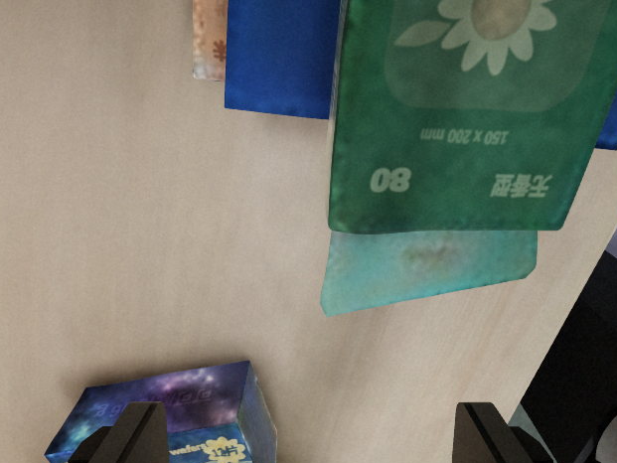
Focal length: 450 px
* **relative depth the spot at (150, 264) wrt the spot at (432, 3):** 18 cm.
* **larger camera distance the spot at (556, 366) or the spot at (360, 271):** The spot at (556, 366).
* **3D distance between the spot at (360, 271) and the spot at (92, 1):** 19 cm.
